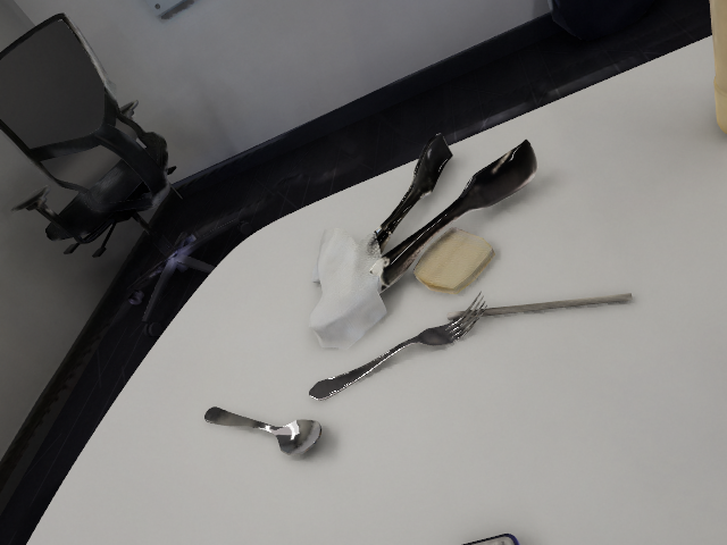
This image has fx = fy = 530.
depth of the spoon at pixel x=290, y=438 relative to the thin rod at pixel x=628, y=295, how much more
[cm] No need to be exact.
6 cm
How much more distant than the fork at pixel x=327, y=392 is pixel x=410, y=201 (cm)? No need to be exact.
13 cm
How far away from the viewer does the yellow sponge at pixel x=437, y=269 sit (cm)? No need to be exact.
52 cm
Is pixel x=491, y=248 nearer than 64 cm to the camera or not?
Yes
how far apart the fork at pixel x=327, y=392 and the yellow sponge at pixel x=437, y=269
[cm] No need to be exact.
16 cm
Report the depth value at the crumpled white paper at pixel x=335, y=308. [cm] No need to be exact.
52 cm
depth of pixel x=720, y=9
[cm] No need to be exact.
41 cm
